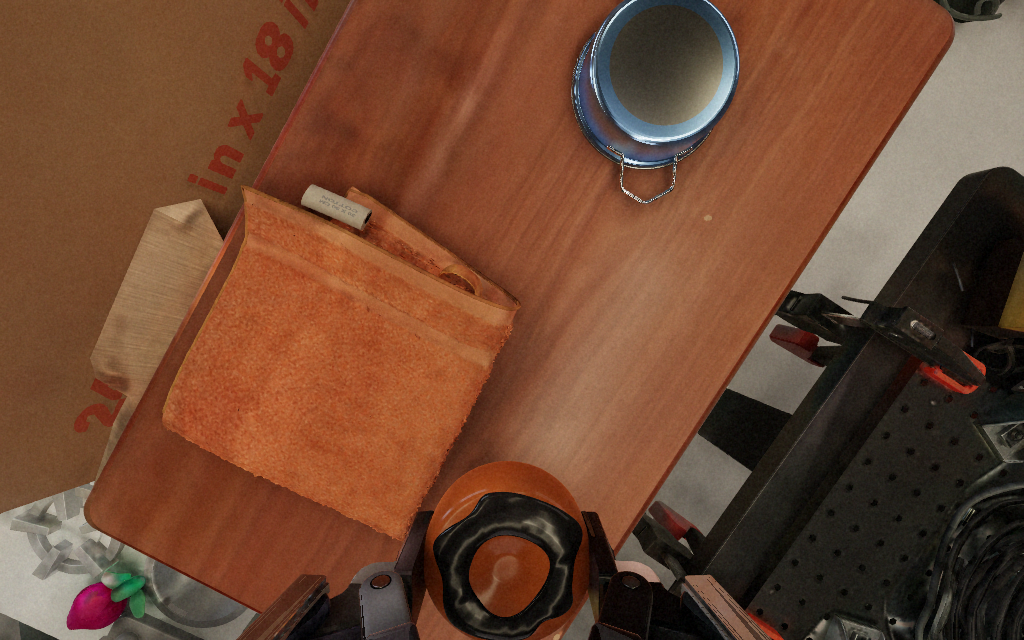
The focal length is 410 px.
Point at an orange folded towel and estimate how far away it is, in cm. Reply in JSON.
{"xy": [343, 371], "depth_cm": 25.3}
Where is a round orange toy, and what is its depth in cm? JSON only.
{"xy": [530, 572], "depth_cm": 14.1}
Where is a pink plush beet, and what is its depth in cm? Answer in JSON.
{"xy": [113, 601], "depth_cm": 58.2}
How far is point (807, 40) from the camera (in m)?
0.269
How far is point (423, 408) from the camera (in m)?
0.247
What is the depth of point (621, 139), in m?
0.248
